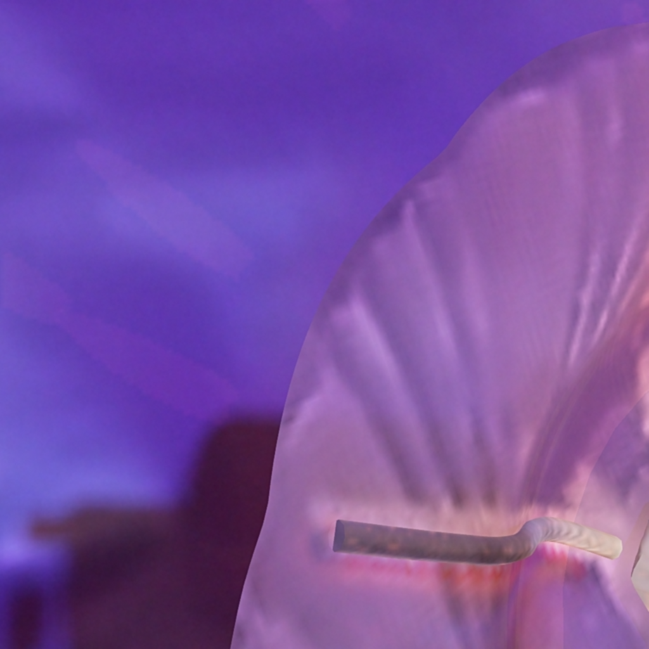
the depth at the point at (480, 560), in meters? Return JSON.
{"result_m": 0.092}
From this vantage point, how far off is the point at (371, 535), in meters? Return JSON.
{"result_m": 0.084}
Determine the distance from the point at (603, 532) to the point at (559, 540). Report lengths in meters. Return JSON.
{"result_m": 0.008}
